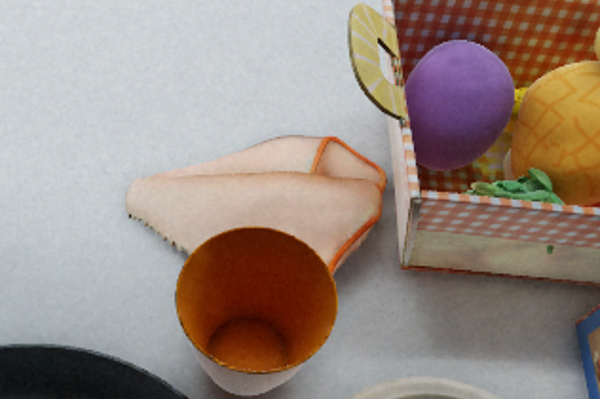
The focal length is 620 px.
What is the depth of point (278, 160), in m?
0.434
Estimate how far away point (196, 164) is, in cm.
44.0
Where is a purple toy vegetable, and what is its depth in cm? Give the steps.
Position in the image: (454, 99)
Edges: (451, 41), (470, 163)
Apparent size = sqrt((470 - 451)**2 + (163 - 41)**2) = 123 px
Actual size ~ 8.0 cm
Depth = focal length * actual size / apparent size = 620 * 8.0 / 123 = 40.3 cm
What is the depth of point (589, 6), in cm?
40.9
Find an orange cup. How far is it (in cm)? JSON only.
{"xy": [259, 337], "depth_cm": 37.6}
